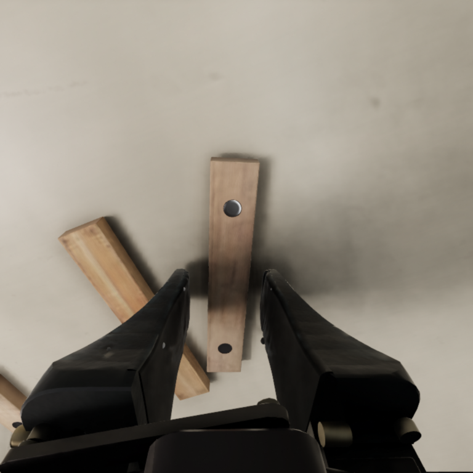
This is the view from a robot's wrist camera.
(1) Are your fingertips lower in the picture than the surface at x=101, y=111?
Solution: yes
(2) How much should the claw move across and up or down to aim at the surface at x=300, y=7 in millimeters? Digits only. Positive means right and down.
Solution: (+25, -101)
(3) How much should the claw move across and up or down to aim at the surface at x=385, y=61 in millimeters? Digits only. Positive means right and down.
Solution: (+55, -86)
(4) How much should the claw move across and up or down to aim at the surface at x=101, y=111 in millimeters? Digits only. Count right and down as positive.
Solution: (-42, -71)
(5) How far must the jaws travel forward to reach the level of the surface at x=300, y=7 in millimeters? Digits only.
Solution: 6
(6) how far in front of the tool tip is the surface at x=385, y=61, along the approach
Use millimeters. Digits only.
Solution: 5
